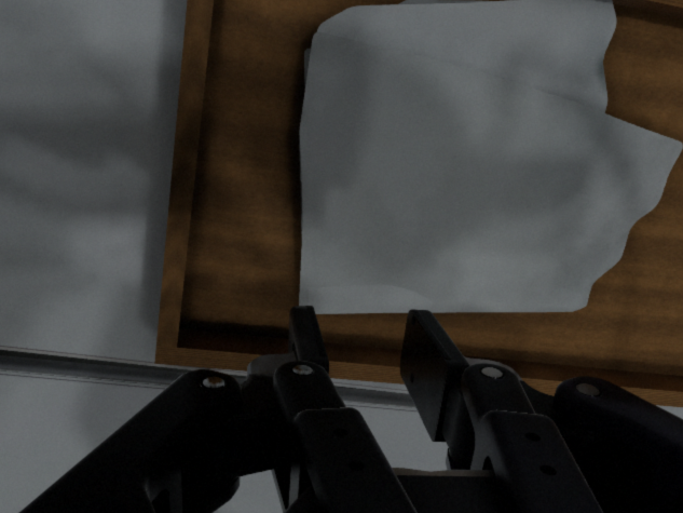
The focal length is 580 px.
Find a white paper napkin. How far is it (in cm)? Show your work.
Pixel: (502, 188)
Edges: (300, 155), (680, 152)
Size in pixels = √((680 − 300)² + (155 − 152)²) = 380 px
Actual size ≈ 14.3 cm
Depth = focal length × actual size / size in pixels = 580 × 14.3 / 380 = 21.8 cm
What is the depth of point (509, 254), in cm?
23.6
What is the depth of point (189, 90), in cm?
19.0
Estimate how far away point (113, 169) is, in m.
0.222
